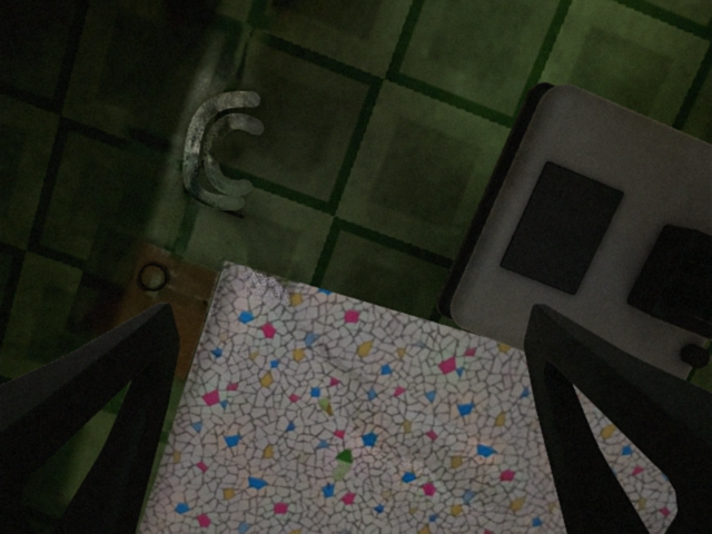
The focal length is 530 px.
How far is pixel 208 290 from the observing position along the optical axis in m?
1.135

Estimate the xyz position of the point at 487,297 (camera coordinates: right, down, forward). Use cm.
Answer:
(23.8, 5.5, 95.2)

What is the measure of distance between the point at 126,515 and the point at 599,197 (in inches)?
37.26

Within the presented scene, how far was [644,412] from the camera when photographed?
8.3 cm

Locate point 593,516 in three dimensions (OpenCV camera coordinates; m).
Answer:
(0.048, 0.050, 0.106)

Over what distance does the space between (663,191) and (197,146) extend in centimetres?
87.5

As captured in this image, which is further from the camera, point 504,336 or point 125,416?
point 504,336

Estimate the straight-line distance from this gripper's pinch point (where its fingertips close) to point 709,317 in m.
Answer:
0.820

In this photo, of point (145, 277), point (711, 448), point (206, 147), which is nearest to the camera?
point (711, 448)

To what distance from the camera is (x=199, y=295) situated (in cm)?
113.6

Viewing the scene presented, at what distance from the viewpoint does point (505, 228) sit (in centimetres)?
93.3

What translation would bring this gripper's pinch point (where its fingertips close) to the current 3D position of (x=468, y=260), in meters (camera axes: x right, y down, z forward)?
(0.221, -0.026, 0.893)

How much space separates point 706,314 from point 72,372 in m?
0.865

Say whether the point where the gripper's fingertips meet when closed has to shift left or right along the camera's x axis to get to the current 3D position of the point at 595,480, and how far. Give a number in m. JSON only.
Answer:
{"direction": "right", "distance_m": 0.051}

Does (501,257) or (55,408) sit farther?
(501,257)

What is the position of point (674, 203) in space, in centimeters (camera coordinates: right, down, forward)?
(55.9, -11.2, 92.3)

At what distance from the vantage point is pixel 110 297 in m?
1.135

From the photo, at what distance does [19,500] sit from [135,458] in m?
0.037

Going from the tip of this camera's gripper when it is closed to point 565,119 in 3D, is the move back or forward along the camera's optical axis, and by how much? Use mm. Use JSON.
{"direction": "forward", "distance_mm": 760}

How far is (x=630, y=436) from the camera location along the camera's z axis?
0.087m

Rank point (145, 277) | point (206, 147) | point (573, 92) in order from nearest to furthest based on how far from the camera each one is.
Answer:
point (573, 92)
point (206, 147)
point (145, 277)

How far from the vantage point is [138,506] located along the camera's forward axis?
114 mm

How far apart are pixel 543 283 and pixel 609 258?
0.125 m

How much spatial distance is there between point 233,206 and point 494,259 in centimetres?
53.1

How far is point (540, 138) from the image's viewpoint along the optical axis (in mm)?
909

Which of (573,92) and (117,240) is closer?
(573,92)

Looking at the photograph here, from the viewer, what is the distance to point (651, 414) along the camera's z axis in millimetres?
81
